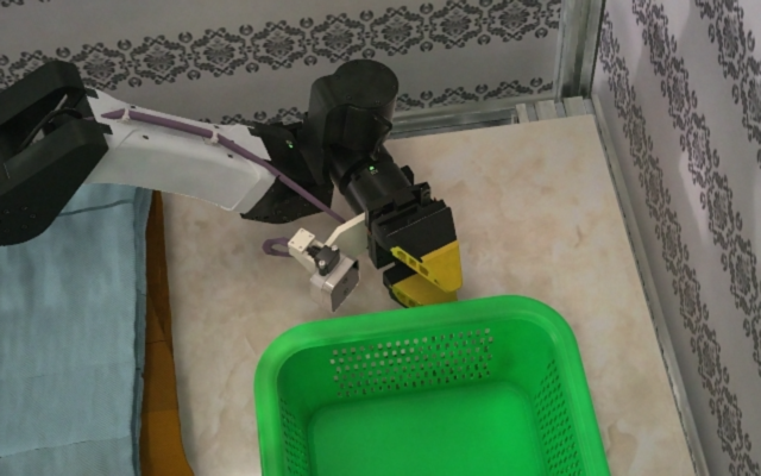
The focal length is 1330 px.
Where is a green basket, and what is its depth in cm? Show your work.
Pixel: (444, 439)
Endpoints: (253, 385), (588, 385)
Span in pixels = 588 - 253 = 335 px
Real span ≈ 27.1 cm
Depth = focal length × real span / span in pixels = 1330 × 27.1 / 335 = 107.6 cm
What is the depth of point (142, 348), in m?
1.122
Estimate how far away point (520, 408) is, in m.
1.169
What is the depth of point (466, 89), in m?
1.426
